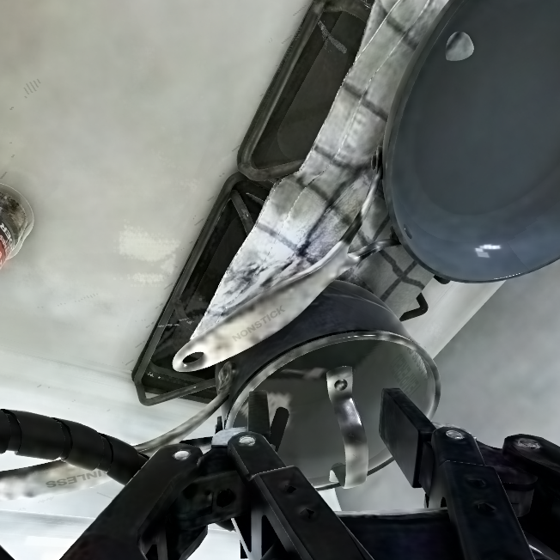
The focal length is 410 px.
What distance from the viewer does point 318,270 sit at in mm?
250

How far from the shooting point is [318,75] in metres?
0.324

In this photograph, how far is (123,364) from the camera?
372 millimetres

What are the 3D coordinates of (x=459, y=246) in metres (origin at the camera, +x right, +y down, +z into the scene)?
(0.140, -0.023, 0.332)

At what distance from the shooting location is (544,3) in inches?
10.72

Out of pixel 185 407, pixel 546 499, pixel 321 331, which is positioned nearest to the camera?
pixel 546 499

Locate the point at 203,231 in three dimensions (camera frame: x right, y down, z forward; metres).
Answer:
(-0.060, -0.035, 0.328)

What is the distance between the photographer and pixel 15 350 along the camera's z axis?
339 millimetres

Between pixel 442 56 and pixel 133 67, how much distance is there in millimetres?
187

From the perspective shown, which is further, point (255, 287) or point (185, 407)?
point (185, 407)

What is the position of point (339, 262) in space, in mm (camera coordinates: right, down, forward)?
(36, -8, 257)

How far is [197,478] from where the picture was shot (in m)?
0.103

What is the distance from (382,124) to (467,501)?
251 millimetres

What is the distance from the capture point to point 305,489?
0.085 m

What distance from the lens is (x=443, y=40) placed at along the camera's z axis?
265mm

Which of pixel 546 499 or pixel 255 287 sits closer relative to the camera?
pixel 546 499

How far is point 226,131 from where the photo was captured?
30.3cm

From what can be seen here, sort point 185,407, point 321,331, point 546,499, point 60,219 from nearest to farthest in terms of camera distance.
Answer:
1. point 546,499
2. point 321,331
3. point 60,219
4. point 185,407

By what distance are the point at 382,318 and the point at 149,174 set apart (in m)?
0.194

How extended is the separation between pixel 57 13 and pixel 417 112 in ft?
0.724

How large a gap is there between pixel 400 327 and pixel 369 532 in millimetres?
220

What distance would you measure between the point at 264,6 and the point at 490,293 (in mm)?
319

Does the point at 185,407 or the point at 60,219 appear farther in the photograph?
the point at 185,407
